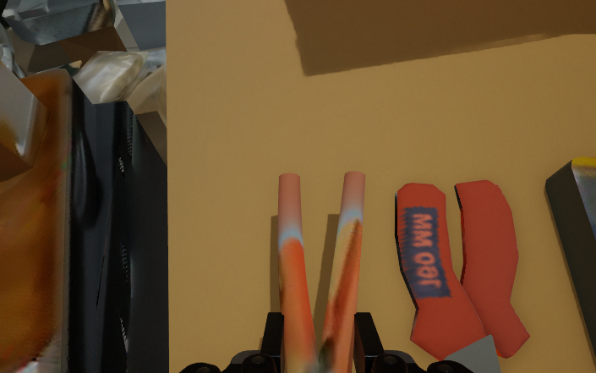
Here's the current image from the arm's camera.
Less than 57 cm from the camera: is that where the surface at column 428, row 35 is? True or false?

true

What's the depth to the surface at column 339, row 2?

33.8 cm

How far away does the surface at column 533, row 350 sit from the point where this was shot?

21.6 cm

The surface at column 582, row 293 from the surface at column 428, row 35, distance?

21.9 cm

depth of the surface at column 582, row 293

22.4 cm

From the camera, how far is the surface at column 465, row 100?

29.2 cm

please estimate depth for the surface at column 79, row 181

24.0 cm

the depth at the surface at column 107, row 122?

28.4 cm

